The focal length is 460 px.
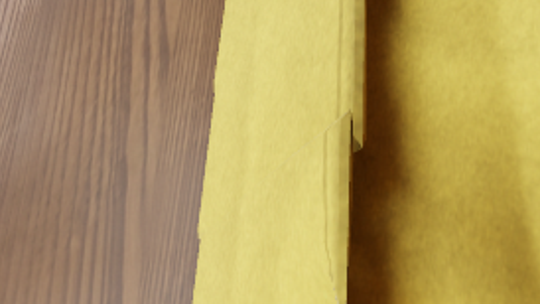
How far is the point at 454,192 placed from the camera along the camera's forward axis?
0.388 ft

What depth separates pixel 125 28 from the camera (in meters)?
0.265

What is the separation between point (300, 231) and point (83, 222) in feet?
0.489

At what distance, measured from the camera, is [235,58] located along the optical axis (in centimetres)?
18.3

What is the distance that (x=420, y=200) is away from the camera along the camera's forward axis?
4.87 inches

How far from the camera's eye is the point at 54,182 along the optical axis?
25.1 centimetres

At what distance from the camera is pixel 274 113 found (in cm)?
13.9

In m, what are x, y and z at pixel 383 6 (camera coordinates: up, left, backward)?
(0.048, -0.040, -0.160)

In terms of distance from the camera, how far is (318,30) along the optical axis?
12.9cm

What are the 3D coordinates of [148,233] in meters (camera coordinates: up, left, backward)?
(-0.034, 0.045, -0.195)

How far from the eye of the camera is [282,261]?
108 millimetres

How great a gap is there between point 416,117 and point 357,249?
0.043m

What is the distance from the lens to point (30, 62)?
0.315 m

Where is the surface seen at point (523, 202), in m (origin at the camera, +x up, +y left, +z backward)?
(-0.012, -0.064, -0.106)

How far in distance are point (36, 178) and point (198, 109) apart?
0.350 feet
